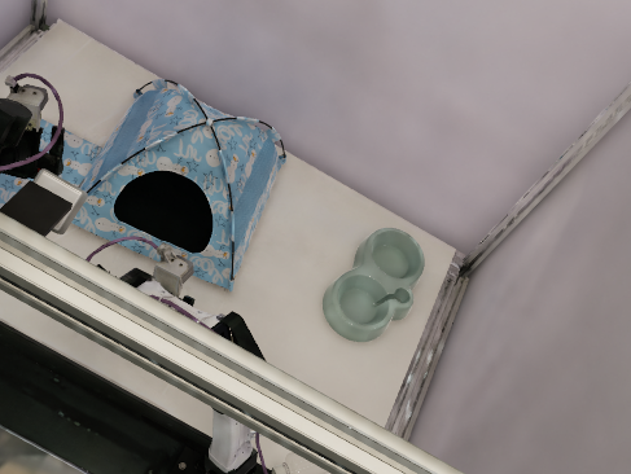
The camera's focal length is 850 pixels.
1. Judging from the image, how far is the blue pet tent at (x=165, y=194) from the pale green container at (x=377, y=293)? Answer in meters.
0.52 m.
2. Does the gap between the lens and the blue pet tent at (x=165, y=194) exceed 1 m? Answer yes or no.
Yes.
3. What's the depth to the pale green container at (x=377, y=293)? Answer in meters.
1.93 m.
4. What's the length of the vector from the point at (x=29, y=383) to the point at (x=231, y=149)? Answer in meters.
0.58 m.
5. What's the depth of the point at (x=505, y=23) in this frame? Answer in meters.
1.58 m.
